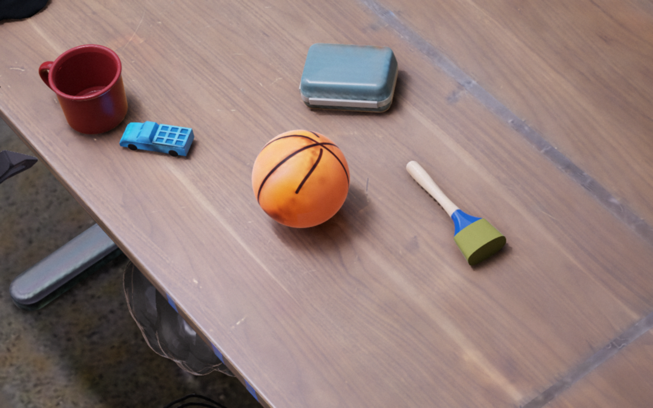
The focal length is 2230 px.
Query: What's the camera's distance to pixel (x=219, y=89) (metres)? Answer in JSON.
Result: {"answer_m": 2.85}
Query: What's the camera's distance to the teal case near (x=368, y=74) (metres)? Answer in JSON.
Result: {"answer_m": 2.76}
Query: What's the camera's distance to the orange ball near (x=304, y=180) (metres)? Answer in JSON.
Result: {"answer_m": 2.60}
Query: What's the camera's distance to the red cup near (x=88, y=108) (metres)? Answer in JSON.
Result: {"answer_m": 2.78}
